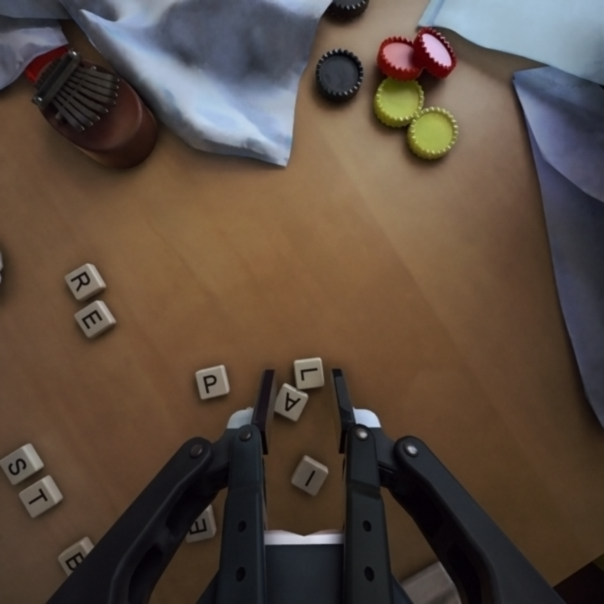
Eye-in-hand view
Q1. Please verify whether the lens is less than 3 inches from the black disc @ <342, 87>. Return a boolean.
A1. false

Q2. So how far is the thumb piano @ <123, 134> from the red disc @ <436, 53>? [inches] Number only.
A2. 8

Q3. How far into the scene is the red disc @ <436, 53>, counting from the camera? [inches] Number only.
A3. 6

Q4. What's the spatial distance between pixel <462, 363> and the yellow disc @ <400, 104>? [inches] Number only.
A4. 7

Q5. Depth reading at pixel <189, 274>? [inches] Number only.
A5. 6

